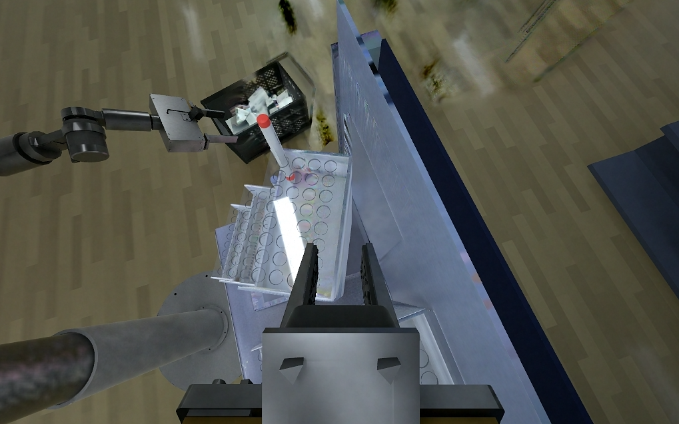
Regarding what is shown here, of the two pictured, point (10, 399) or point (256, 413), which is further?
point (10, 399)

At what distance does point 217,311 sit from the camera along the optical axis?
3.740 feet

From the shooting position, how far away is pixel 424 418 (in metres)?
0.064

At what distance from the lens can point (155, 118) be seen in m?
0.621

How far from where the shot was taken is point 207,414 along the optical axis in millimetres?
64

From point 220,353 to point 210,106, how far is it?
1.377m

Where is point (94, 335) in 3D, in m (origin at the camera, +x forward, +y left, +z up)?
(0.585, 0.572, -0.289)

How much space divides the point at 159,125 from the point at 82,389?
2.035 feet

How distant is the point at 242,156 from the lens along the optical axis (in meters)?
1.584

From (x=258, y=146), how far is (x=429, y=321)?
1605 mm

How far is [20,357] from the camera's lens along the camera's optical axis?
452 millimetres

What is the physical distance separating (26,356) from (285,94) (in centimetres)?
161.3

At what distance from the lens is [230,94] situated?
61.34 inches

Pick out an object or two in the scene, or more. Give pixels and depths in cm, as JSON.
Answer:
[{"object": "white marker", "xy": [276, 150], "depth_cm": 23.9}]

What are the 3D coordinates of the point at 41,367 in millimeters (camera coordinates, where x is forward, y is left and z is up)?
(470, 560, -293)

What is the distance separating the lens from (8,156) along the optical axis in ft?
1.666

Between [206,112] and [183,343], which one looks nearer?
[206,112]

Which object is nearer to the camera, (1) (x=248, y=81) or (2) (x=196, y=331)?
(2) (x=196, y=331)
